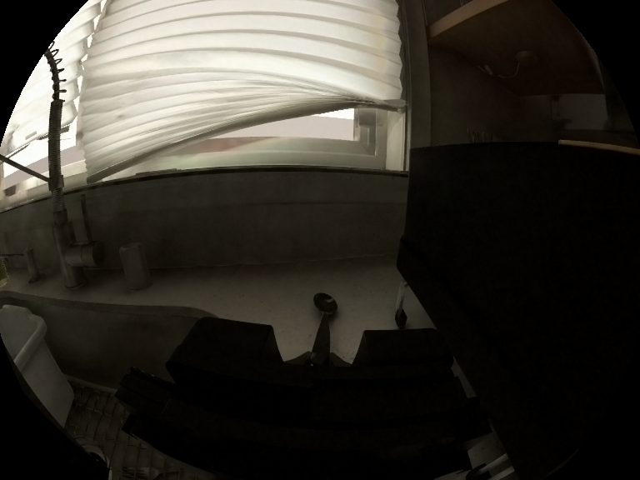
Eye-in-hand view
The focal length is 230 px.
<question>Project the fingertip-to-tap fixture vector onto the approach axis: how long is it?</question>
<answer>Approximately 8.8 cm</answer>
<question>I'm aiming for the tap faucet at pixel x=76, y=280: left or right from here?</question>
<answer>Left</answer>
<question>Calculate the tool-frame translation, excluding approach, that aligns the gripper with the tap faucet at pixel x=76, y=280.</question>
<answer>Left 43.2 cm and down 2.3 cm</answer>
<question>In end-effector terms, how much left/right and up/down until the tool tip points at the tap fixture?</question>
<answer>Left 36.5 cm and up 1.5 cm</answer>
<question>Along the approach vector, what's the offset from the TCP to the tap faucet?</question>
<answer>Approximately 6.4 cm</answer>
